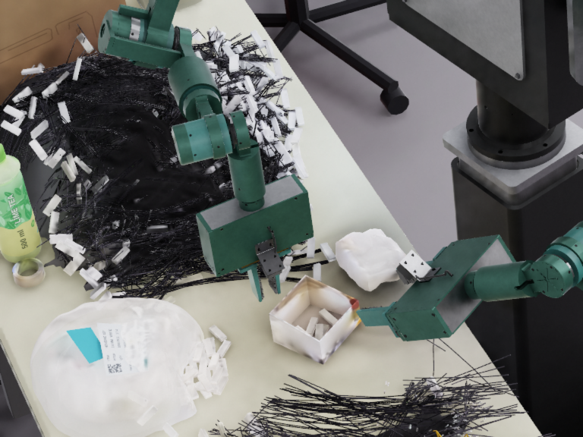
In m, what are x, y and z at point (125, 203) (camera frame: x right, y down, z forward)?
(-0.251, -0.022, 3.354)

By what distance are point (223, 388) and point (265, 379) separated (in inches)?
2.36

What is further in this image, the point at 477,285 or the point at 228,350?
the point at 228,350

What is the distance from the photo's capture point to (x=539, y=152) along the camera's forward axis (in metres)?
2.96

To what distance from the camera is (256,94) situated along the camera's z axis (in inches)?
136.63

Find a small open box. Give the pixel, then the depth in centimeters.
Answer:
(302, 307), 320.3 centimeters

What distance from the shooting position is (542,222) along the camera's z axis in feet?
9.96

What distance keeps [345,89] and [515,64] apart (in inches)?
77.84

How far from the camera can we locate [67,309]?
3.27m

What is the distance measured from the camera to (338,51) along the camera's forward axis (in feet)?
15.43

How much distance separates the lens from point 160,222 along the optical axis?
11.010ft

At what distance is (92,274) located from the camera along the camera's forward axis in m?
3.27

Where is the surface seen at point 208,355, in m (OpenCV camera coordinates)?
(-0.118, 0.195, 3.155)

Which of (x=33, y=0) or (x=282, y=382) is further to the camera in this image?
(x=33, y=0)

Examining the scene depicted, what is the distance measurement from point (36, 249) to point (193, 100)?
501 mm

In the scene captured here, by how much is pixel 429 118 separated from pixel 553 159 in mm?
1659

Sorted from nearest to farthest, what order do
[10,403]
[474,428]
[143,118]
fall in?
1. [474,428]
2. [143,118]
3. [10,403]

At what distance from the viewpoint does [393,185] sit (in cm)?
449.3
